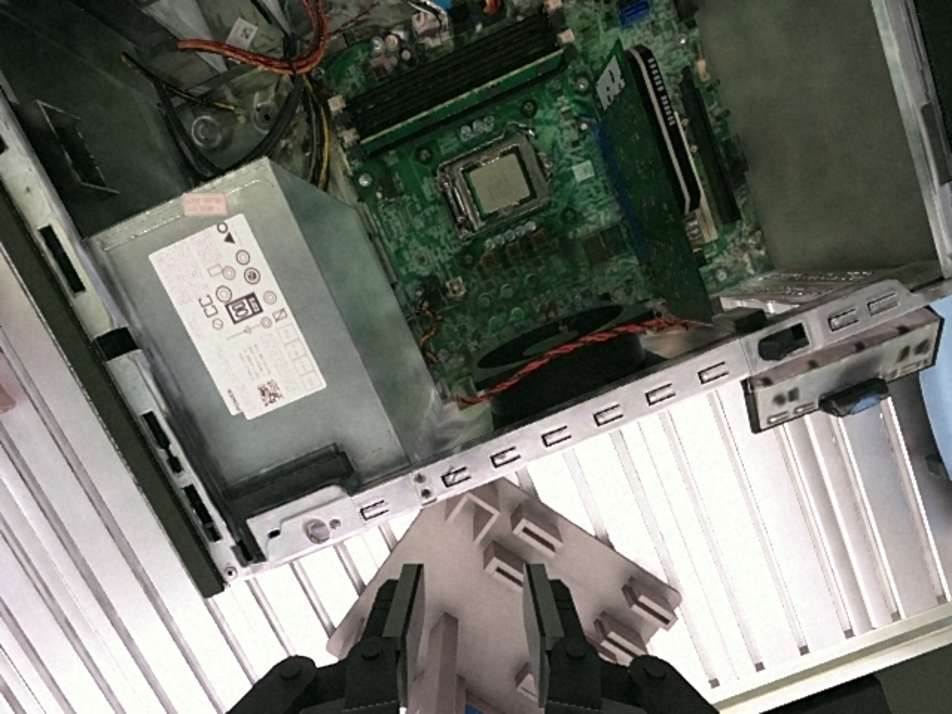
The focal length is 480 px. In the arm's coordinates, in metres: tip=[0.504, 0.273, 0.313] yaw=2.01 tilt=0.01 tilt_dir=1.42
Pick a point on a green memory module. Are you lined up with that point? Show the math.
Green memory module: at (417, 121)
Where the gripper would land: (473, 417)
Gap right in the image ≈ -0.036 m
Gap up in the image ≈ 0.204 m
Image right, in the arm's axes = (cos(yaw), sin(yaw)) = (cos(2.01), sin(2.01)) = (-0.425, 0.905)
Image up, in the arm's axes = (-sin(yaw), cos(yaw)) = (-0.905, -0.425)
Move = gap right · image right + gap up · image up = -0.036 · (-0.425, 0.905) + 0.204 · (-0.905, -0.425) = (-0.169, -0.119) m
Goal = tip + move = (0.504, 0.273) + (-0.169, -0.119) = (0.335, 0.154) m
Distance to move = √((-0.169)² + (-0.119)²) = 0.207 m
Lined up (within 0.02 m)? 0.207 ≥ 0.02, so no
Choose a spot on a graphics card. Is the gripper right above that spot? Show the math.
Graphics card: at (628, 98)
Where the gripper would land: (473, 417)
Gap right in the image ≈ 0.084 m
Gap up in the image ≈ 0.204 m
Image right, in the arm's axes = (cos(yaw), sin(yaw)) = (cos(2.01), sin(2.01)) = (-0.425, 0.905)
Image up, in the arm's axes = (-sin(yaw), cos(yaw)) = (-0.905, -0.425)
Move = gap right · image right + gap up · image up = 0.084 · (-0.425, 0.905) + 0.204 · (-0.905, -0.425) = (-0.220, -0.011) m
Goal = tip + move = (0.504, 0.273) + (-0.220, -0.011) = (0.284, 0.262) m
Distance to move = √((-0.220)² + (-0.011)²) = 0.220 m
Lined up (within 0.02 m)? 0.220 ≥ 0.02, so no
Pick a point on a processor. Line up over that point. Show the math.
Processor: at (497, 186)
Where the gripper would land: (473, 417)
Gap right in the image ≈ 0.016 m
Gap up in the image ≈ 0.168 m
Image right, in the arm's axes = (cos(yaw), sin(yaw)) = (cos(2.01), sin(2.01)) = (-0.425, 0.905)
Image up, in the arm's axes = (-sin(yaw), cos(yaw)) = (-0.905, -0.425)
Move = gap right · image right + gap up · image up = 0.016 · (-0.425, 0.905) + 0.168 · (-0.905, -0.425) = (-0.159, -0.057) m
Goal = tip + move = (0.504, 0.273) + (-0.159, -0.057) = (0.345, 0.216) m
Distance to move = √((-0.159)² + (-0.057)²) = 0.169 m
Lined up before moving (within 0.02 m)? 0.169 ≥ 0.02, so no
